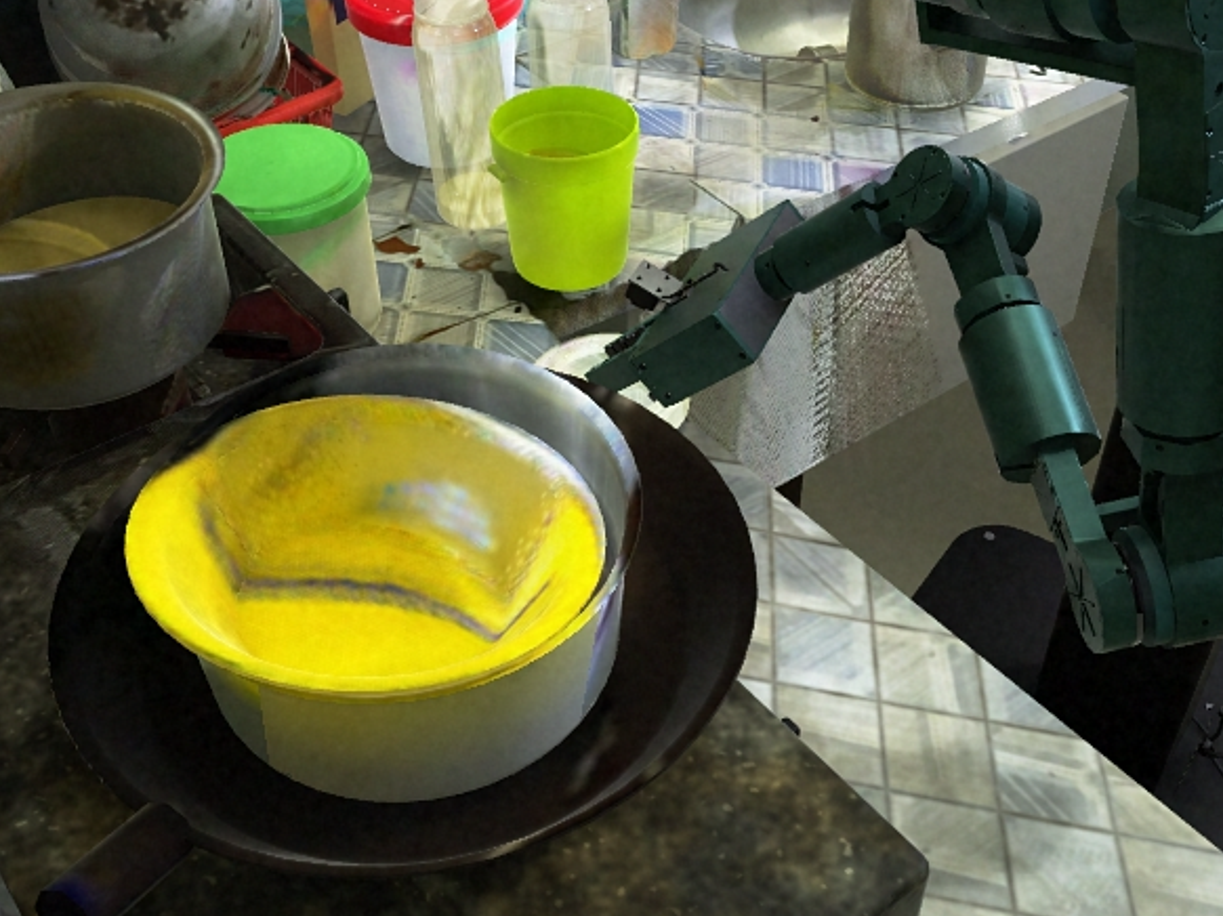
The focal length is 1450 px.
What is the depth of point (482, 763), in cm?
61.1
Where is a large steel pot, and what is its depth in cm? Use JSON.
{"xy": [7, 265], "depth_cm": 89.0}
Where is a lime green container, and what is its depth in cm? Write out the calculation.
Location: (585, 194)
Endpoints: (558, 289), (566, 86)
Apparent size = sqrt((566 - 558)**2 + (289 - 86)**2) = 203 px
Physical size ~ 17.3 cm
Distance = focal length * physical size / apparent size = 1450 * 17.3 / 203 = 123.6 cm
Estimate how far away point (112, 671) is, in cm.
64.1
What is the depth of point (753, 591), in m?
0.641
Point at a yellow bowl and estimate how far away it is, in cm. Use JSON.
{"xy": [387, 517], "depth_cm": 68.7}
